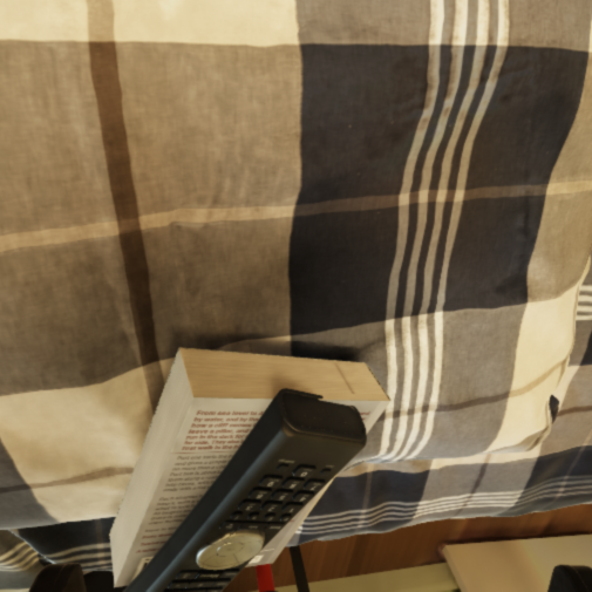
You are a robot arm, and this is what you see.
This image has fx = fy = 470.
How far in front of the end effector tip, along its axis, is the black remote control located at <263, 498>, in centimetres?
9.0 centimetres forward.
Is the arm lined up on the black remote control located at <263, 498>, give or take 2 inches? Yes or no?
No.
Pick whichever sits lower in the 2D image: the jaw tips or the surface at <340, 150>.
In the 2D image, the jaw tips appear lower than the surface at <340, 150>.
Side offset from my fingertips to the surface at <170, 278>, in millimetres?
Should be 61 millimetres to the left.
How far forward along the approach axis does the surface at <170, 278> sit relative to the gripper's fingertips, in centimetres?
Approximately 12.9 centimetres.
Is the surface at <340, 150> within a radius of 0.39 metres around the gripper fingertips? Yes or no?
Yes.
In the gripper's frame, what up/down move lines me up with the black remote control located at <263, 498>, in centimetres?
It's 9.1 centimetres down.
